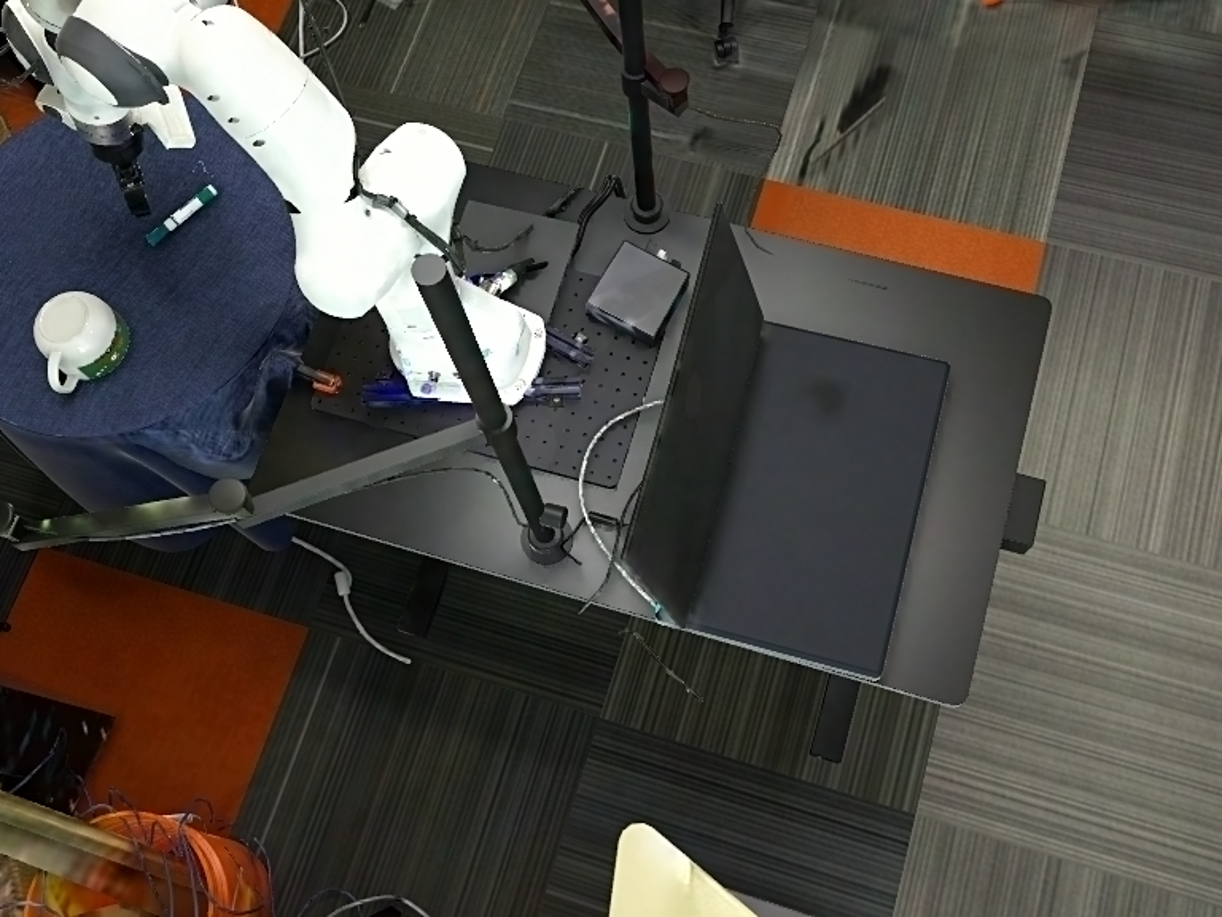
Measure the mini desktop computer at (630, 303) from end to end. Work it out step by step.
Actual size: about 11.9 cm
Edge pixels: (617, 329), (656, 256)
Size in the image = sqrt((656 - 617)^2 + (329 - 256)^2) = 83 px
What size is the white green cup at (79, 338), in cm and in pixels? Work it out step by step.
Actual size: about 13.3 cm
Edge pixels: (58, 294), (99, 377)
Size in the image = sqrt((99 - 58)^2 + (377 - 294)^2) = 93 px
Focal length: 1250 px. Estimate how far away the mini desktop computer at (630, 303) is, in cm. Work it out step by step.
Distance = focal length * actual size / size in the image = 1250 * 11.9 / 83 = 179.2 cm
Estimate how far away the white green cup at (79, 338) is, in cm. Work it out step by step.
Distance = focal length * actual size / size in the image = 1250 * 13.3 / 93 = 178.8 cm
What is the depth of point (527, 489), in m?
1.456
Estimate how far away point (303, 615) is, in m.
2.501
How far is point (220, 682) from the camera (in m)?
2.469
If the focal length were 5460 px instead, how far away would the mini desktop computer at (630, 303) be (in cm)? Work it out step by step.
Distance = focal length * actual size / size in the image = 5460 * 11.9 / 83 = 782.8 cm
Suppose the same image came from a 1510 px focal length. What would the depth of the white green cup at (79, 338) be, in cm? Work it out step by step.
Distance = focal length * actual size / size in the image = 1510 * 13.3 / 93 = 215.9 cm
